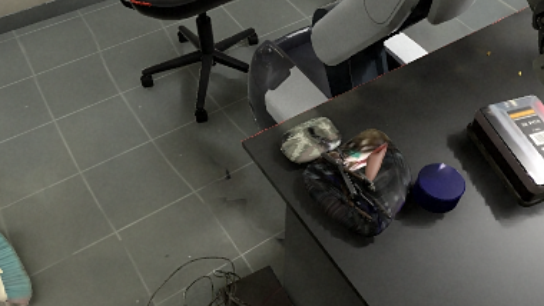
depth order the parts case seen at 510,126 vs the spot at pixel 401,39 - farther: The spot at pixel 401,39.
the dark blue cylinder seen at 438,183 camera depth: 25.9 inches.
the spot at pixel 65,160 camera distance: 68.8 inches.
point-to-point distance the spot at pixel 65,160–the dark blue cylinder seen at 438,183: 58.4 inches.
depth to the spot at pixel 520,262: 24.4 inches.
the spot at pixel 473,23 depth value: 88.5 inches.
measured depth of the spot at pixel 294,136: 29.3 inches.
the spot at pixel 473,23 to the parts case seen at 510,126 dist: 69.1 inches.
